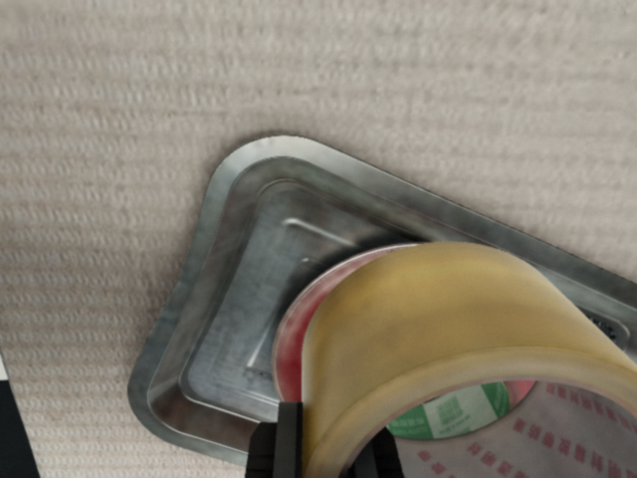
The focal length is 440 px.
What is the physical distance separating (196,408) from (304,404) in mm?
150

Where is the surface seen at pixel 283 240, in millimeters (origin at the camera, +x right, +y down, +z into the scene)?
(-17, 1, 208)

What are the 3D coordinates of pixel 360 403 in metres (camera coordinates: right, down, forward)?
(0.009, 0.035, 0.094)

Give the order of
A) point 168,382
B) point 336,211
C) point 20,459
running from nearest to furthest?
1. point 336,211
2. point 168,382
3. point 20,459

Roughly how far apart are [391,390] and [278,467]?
33mm

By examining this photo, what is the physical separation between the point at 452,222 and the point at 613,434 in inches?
3.74

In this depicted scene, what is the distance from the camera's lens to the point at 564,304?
0.11 meters

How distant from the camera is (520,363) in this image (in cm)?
9.1

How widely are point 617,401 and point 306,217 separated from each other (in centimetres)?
13.7

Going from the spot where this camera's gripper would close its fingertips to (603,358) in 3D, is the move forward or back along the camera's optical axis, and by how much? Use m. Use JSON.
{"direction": "back", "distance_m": 0.029}

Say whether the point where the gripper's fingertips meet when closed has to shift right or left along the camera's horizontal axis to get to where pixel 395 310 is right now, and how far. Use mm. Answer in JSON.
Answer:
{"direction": "right", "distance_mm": 19}

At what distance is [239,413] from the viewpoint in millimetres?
253

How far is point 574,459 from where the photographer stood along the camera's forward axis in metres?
0.14

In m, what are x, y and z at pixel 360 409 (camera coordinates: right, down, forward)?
(0.009, 0.037, 0.095)

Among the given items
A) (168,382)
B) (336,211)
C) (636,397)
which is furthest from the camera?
(168,382)

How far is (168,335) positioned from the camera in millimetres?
212

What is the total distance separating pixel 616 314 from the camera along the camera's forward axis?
0.740 feet

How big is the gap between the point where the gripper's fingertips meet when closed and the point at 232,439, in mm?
149

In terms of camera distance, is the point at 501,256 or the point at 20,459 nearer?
the point at 501,256

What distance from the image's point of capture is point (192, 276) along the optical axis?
20.0cm

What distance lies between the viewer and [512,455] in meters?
0.15

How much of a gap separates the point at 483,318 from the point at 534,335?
0.035 feet

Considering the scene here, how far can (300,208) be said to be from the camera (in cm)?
20.2

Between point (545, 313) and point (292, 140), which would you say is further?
point (292, 140)

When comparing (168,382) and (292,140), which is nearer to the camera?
(292,140)

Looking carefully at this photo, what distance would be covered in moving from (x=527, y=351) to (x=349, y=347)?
1.59 inches

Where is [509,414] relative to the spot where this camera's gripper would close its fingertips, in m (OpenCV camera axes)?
(0.070, 0.008, 0.045)
